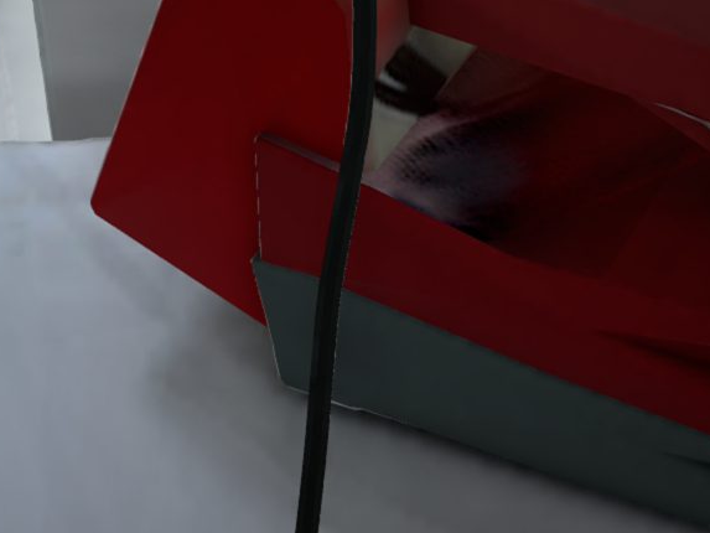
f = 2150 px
The 3D distance between the point at (136, 107) and the black iron cord at (325, 315) comes to 14.4 centimeters.
The camera sees the point at (278, 211) at a depth of 61.9 centimeters.
Comparing how far the black iron cord at (325, 315) and the point at (687, 476) are from the camera, the nearer is the black iron cord at (325, 315).
The scene depth at the point at (169, 371) is 67.6 centimeters.
The distance between the lens and the point at (481, 334) is 61.0 centimeters.
The picture puts the point at (224, 428) at a depth of 65.4 centimeters.
